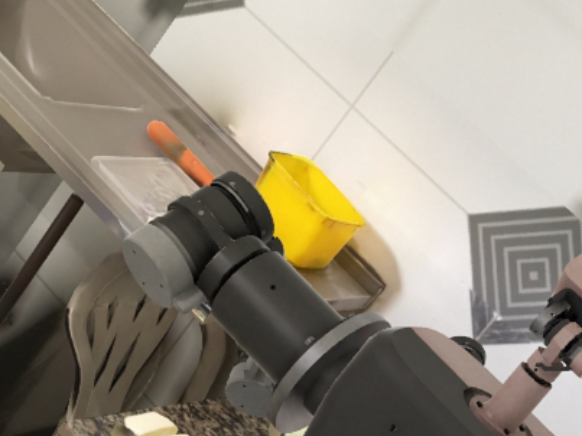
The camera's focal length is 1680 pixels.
Question: How much depth separates the point at x=213, y=244 from the point at x=205, y=345? In m, please. Digits only.
Answer: 1.11

Question: Please report the distance between the lens and the point at x=431, y=354. In m, please. Digits only.
Answer: 1.74

Question: Which sits further from the lens, the point at x=44, y=116 or the point at x=510, y=378?
Answer: point at x=44, y=116

Question: camera to the point at x=171, y=83 distance pls
In m, please. Digits only.
Answer: 3.07

Question: I want to know how far the point at x=549, y=387 is from the camera. In m, please. Digits only.
Answer: 1.69

Question: Find the distance between the point at x=171, y=83 and the point at x=205, y=345. In m, please. Digits only.
Answer: 0.49

